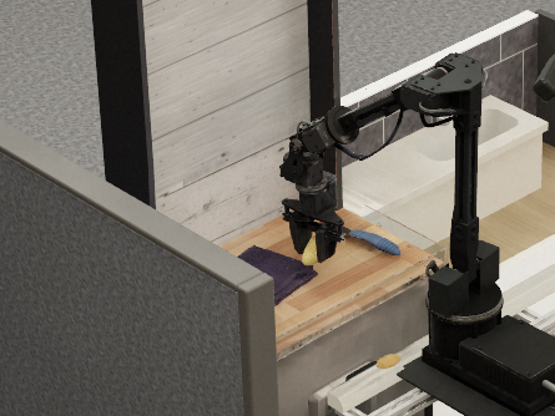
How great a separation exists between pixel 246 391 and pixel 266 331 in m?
0.082

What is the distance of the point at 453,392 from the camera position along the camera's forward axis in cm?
325.7

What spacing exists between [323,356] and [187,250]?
1.302 ft

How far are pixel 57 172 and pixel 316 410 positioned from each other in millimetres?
485

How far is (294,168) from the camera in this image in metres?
3.336

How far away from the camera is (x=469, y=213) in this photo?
319.2cm

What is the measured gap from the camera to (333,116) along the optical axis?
326.3 cm

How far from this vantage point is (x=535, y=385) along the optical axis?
3.176 metres

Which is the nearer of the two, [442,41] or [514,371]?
[514,371]

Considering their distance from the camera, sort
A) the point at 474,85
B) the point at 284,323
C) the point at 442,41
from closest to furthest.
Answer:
the point at 474,85
the point at 284,323
the point at 442,41

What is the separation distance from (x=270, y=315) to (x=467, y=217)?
284 millimetres

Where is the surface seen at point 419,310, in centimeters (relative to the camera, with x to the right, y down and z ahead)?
(19.2, 13.9, 355.7)

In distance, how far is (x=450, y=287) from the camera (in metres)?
3.206

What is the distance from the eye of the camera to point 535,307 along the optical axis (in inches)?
149.69

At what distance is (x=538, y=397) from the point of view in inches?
125.59

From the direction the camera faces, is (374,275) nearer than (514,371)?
No

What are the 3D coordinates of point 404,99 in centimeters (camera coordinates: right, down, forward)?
(15.0, -12.9, 311.1)
